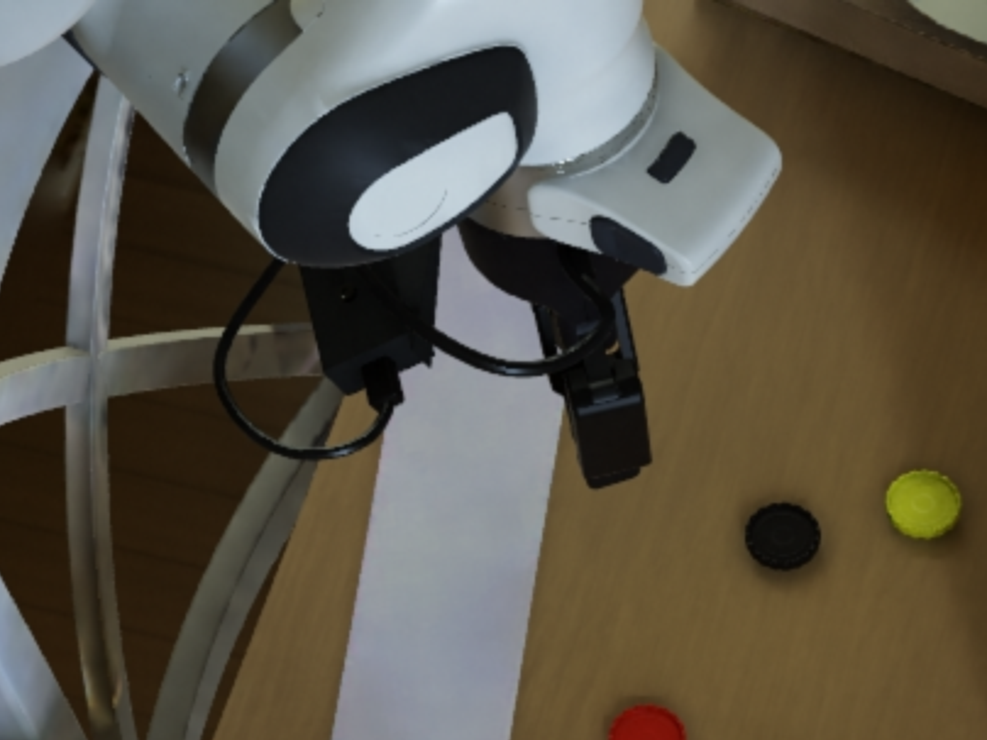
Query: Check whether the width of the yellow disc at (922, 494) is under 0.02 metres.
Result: no
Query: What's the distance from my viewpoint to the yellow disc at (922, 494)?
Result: 2.3 metres
